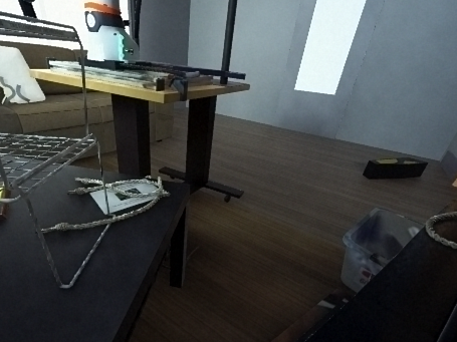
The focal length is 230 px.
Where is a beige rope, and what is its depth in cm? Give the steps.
Location: (139, 182)
Edge pixels: (110, 188), (161, 188)
Span in pixels = 161 - 110 = 51 px
Actual span ≈ 14.6 cm
Depth = focal length × actual span / span in pixels = 230 × 14.6 / 51 = 65.8 cm
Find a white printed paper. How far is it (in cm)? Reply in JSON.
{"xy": [115, 197], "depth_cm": 65.1}
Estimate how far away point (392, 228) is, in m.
1.143
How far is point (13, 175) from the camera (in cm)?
71.8
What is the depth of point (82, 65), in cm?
41.4
